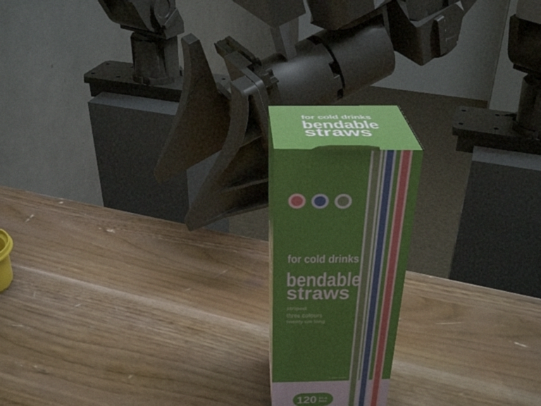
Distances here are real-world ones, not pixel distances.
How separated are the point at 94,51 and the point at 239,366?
51.91 inches

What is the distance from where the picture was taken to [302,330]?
15.06 inches

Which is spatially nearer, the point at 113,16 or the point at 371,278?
the point at 371,278

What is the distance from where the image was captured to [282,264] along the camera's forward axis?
0.356 meters

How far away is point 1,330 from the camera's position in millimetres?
494

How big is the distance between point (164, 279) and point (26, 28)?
102.0 cm

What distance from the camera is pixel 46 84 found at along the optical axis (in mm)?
1462

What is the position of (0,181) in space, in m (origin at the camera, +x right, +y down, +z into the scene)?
(-0.572, -0.046, 1.373)

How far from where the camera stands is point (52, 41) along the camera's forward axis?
57.28 inches

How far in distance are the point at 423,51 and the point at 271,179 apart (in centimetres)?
23.2

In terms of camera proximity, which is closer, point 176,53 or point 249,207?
point 249,207

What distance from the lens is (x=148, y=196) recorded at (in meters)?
0.919

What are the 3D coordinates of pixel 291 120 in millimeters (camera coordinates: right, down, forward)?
(12, -44, 348)

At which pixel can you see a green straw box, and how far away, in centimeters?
(326, 326), 38.2 centimeters

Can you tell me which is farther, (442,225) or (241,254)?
(442,225)

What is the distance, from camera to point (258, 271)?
558 mm

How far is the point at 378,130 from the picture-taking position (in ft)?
1.116

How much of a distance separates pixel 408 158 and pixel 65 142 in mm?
1367
